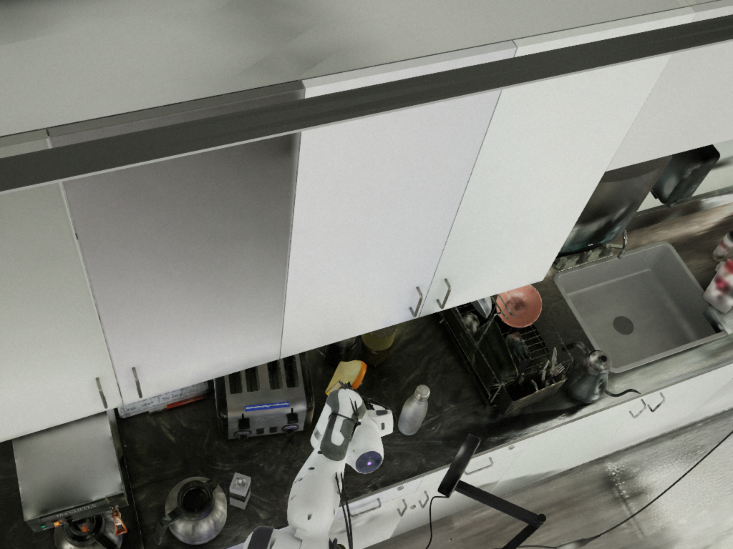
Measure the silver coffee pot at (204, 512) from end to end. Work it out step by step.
Actual span ~ 18.1 cm
Endpoints: (190, 477), (190, 544)
Span in the image = 544 - 477 = 67 px
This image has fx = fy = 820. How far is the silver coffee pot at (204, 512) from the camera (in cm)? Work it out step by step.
Depth = focal length * actual span / span in the image = 820 * 18.1 / 67 = 221.5 cm
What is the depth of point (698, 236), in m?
3.128
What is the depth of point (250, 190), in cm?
148.7
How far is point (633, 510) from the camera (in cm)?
341.2
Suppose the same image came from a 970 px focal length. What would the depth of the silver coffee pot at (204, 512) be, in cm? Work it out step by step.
Depth = focal length * actual span / span in the image = 970 * 18.1 / 67 = 262.0 cm
